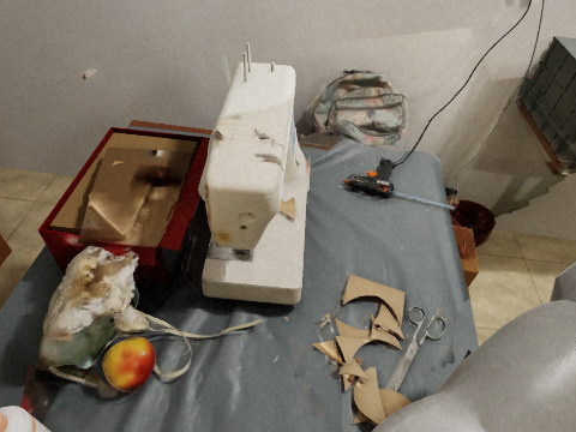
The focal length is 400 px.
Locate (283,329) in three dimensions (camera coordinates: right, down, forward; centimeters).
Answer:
(-0.8, 19.0, 66.0)

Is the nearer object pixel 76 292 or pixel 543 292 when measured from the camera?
pixel 76 292

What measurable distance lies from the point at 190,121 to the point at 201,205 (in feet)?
3.47

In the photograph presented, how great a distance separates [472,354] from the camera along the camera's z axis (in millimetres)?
348

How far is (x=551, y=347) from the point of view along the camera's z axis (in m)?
0.32

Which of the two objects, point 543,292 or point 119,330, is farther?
point 543,292

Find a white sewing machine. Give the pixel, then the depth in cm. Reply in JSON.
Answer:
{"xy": [269, 270], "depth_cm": 65.9}

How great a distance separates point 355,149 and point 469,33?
76.5 cm

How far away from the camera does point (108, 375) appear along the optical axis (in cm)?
53.8

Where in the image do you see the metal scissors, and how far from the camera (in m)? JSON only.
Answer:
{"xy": [397, 377], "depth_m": 0.614}

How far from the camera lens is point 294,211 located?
751mm

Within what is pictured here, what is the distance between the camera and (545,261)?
1.94m

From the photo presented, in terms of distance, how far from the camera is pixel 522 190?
6.116 ft

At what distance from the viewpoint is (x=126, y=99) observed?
5.684 feet

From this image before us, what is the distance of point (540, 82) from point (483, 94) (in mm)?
187

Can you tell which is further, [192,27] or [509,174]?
[509,174]

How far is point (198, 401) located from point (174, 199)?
1.064 ft

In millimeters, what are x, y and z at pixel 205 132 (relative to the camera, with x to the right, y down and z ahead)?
(-216, -218, 1029)

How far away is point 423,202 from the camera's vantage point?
885mm

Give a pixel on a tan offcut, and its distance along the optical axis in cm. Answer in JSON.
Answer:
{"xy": [352, 345], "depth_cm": 63.9}

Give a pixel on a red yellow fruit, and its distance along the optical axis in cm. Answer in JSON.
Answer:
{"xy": [124, 360], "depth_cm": 54.2}
